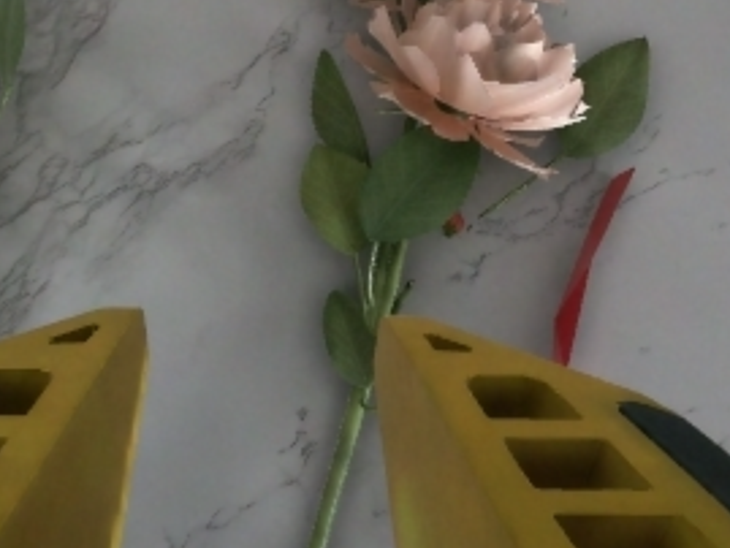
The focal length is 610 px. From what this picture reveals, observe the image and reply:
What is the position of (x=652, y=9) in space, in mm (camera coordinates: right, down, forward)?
(106, -100, 232)

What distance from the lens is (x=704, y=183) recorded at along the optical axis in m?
0.22

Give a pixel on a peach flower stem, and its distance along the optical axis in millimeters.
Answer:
(454, 99), 172 millimeters

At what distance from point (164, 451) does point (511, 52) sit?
156 millimetres

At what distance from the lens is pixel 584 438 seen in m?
0.07

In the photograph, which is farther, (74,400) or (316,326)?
(316,326)

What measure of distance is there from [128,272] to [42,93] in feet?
0.25

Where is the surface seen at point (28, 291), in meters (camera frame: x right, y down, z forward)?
(-0.113, 0.006, 0.194)

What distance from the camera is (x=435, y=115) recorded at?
0.614 ft

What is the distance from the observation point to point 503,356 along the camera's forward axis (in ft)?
0.28

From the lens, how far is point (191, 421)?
0.640ft

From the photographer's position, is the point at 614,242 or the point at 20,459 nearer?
the point at 20,459

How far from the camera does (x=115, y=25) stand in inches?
8.24

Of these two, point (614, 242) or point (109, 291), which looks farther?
point (614, 242)

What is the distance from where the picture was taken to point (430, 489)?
0.245 ft

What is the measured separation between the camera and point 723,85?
0.23 m

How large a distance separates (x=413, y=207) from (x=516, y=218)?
1.89 inches

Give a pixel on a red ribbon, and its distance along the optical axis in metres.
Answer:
(614, 193), 0.211 metres

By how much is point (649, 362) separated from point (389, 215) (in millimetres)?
97
